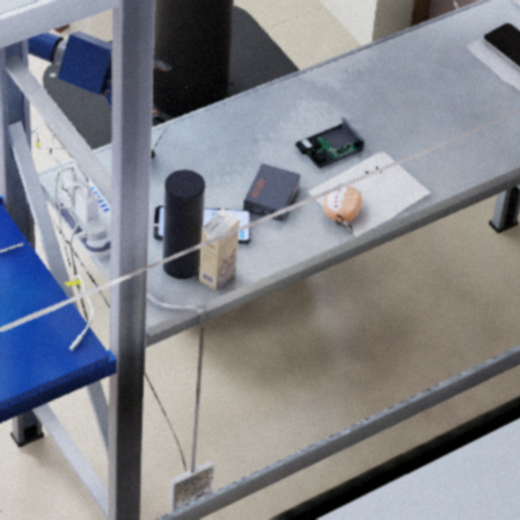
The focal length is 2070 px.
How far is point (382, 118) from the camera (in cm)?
372.2
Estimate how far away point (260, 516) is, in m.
3.98
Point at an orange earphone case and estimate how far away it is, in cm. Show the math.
Location: (343, 207)
Edges: (323, 201), (357, 212)
Size in the image = √((357 − 323)² + (212 − 201)²) = 36 px
Actual size ≈ 6.1 cm
Depth = focal length × actual size ÷ size in the image = 2070 × 6.1 ÷ 36 = 350.8 cm
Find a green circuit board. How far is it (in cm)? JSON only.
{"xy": [321, 157], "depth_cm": 361.5}
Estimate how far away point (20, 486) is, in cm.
397.6
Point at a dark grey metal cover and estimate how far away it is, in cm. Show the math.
Location: (266, 187)
Edges: (252, 182), (290, 201)
Size in the image = √((290 − 252)² + (201 − 182)²) = 42 px
Actual size ≈ 7.5 cm
Depth = focal length × actual size ÷ size in the image = 2070 × 7.5 ÷ 42 = 369.6 cm
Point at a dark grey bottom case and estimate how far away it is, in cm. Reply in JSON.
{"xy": [337, 134], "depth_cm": 368.2}
